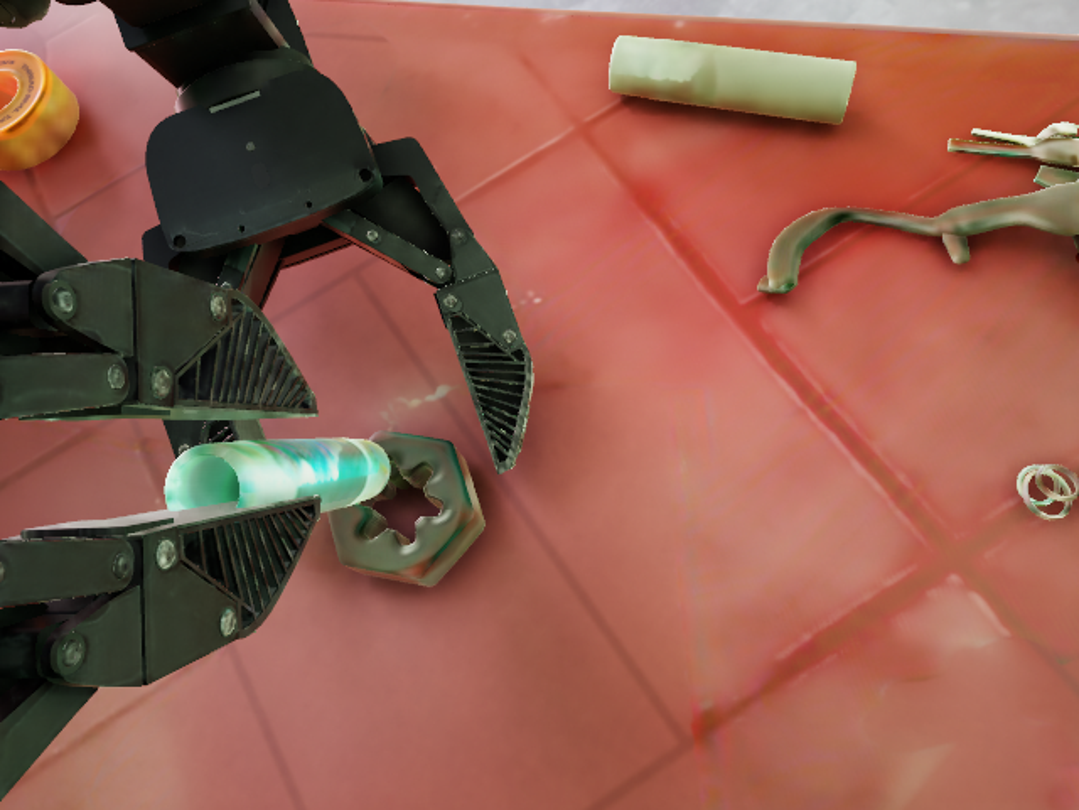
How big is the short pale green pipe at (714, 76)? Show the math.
Real size ≈ 10.4 cm
Opposite edges: (610, 63), (849, 93)
Size in the image = √((849 - 610)² + (93 - 63)²) = 241 px
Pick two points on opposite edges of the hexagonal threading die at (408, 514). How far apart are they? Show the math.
Real size ≈ 5.8 cm
Opposite edges: (374, 576), (450, 440)
Size in the image = √((450 - 374)² + (576 - 440)²) = 156 px
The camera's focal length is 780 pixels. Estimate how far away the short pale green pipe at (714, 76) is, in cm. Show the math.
Distance from the camera = focal length · real size / size in the image = 780 · 10.4 / 241 = 33.7 cm
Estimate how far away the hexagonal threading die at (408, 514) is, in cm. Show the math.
Distance from the camera = focal length · real size / size in the image = 780 · 5.8 / 156 = 29.0 cm
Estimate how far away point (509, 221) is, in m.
0.357
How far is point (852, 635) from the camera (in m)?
0.276
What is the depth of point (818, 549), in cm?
28.8
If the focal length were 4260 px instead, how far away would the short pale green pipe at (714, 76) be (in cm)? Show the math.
Distance from the camera = focal length · real size / size in the image = 4260 · 10.4 / 241 = 183.8 cm
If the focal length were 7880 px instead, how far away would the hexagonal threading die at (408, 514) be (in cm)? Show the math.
Distance from the camera = focal length · real size / size in the image = 7880 · 5.8 / 156 = 293.0 cm
